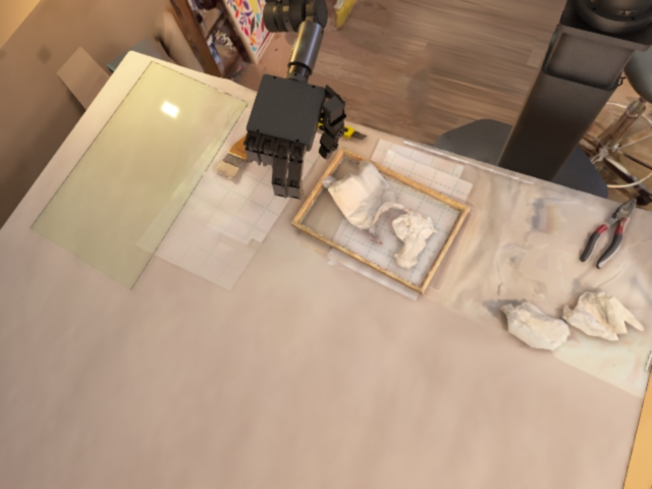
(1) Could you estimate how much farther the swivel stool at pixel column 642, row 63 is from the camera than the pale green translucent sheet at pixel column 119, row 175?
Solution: Just about 170 mm.
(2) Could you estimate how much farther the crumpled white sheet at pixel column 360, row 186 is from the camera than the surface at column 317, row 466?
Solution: Just about 154 mm.
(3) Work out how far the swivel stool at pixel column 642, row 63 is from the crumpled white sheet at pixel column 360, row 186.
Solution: My estimate is 912 mm.
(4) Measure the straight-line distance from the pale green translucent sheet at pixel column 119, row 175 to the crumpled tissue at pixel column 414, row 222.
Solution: Just about 693 mm.
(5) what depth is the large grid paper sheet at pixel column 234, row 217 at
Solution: Its depth is about 1063 mm.
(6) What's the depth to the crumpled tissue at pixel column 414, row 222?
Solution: Roughly 991 mm.
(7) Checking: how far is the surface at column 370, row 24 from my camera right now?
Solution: It's roughly 2398 mm from the lens.
